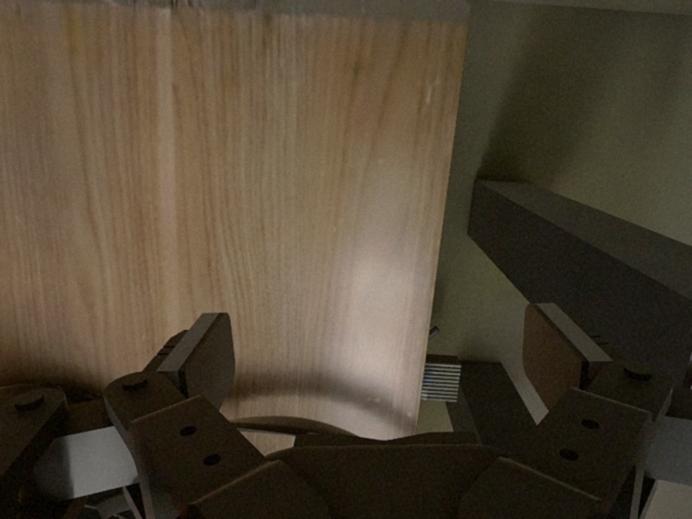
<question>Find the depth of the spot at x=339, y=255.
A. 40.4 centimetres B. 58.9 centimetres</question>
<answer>A. 40.4 centimetres</answer>
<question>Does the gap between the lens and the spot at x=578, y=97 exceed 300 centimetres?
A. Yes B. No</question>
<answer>B. No</answer>
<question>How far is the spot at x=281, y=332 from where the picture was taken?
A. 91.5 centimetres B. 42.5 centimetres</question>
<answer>B. 42.5 centimetres</answer>
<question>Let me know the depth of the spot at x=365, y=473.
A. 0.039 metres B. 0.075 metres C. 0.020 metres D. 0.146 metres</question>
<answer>B. 0.075 metres</answer>
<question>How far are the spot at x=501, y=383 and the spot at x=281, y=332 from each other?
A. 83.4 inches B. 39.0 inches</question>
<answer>B. 39.0 inches</answer>
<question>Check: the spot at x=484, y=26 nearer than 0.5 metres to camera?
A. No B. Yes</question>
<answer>A. No</answer>
